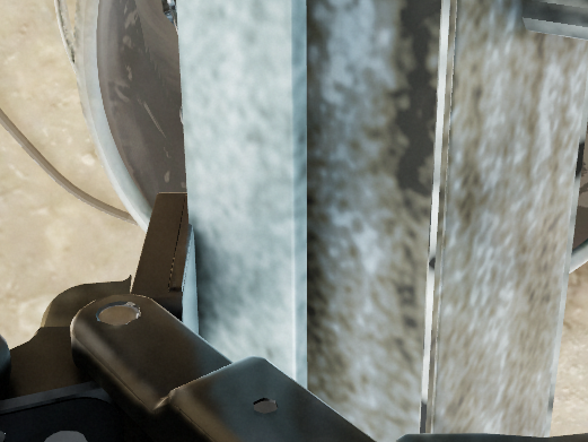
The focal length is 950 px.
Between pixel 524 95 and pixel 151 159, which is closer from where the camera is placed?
pixel 524 95

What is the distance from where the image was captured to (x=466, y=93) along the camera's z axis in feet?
0.412

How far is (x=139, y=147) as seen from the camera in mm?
489

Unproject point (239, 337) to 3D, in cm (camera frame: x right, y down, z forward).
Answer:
(-0.8, 1.7, 14.3)

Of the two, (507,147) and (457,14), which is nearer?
(457,14)

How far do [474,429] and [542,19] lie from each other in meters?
0.068

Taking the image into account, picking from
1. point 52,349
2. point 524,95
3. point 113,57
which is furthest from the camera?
point 113,57

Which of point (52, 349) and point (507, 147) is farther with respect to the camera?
point (507, 147)

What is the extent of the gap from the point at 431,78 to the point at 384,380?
48 mm

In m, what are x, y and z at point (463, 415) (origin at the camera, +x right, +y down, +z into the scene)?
(0.027, 0.031, 0.153)

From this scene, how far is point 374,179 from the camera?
0.132 metres

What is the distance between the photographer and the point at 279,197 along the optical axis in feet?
0.417

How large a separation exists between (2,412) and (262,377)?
32 millimetres

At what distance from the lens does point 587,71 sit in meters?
0.154

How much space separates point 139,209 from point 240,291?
0.334 metres

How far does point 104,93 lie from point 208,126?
32.6 cm

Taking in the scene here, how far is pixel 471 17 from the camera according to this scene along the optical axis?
0.121 metres

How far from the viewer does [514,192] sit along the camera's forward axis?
0.476ft

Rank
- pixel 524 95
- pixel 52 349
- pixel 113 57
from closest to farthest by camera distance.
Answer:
1. pixel 52 349
2. pixel 524 95
3. pixel 113 57

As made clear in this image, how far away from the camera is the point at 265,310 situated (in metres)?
0.137

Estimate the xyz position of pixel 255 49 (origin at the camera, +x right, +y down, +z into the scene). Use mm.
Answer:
(-5, -22, 121)

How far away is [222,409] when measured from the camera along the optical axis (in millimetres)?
90
